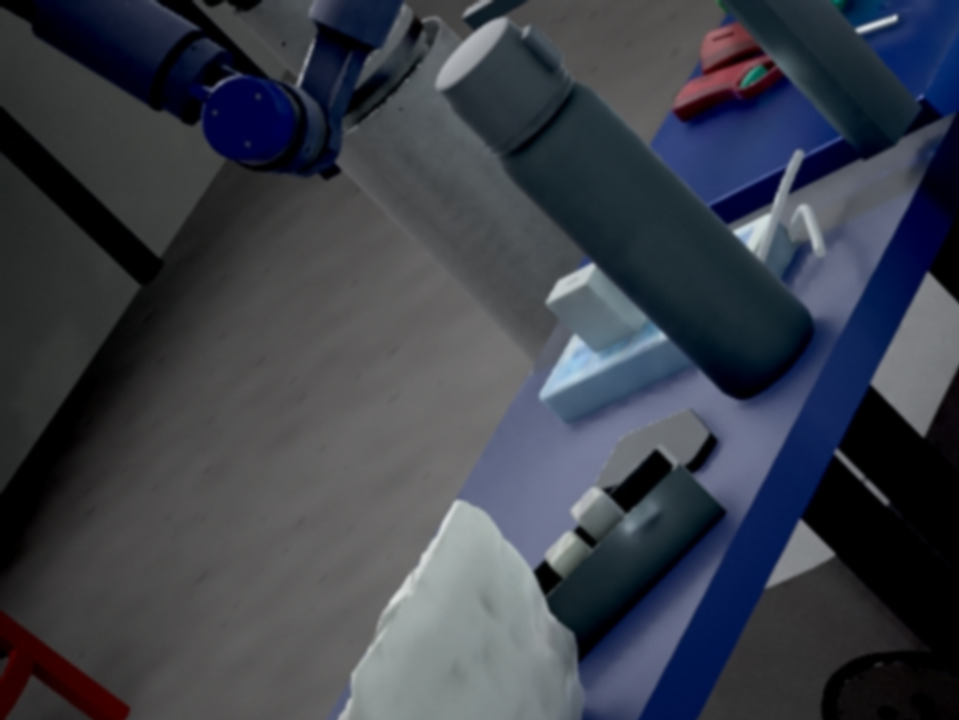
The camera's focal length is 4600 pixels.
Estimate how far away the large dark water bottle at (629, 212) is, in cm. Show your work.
True size ≈ 24.4 cm
Endpoints: (543, 126), (787, 370)
Size in the image = √((787 − 543)² + (370 − 126)²) = 345 px
Distance from the camera = focal length × true size ÷ size in the image = 4600 × 24.4 ÷ 345 = 325.3 cm
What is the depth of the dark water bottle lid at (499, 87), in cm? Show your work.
True size ≈ 8.1 cm
Endpoints: (463, 123), (548, 39)
Size in the image = √((548 − 463)² + (123 − 39)²) = 120 px
Distance from the camera = focal length × true size ÷ size in the image = 4600 × 8.1 ÷ 120 = 310.5 cm
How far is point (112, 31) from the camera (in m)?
3.585
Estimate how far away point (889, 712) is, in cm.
419.9
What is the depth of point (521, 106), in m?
3.084
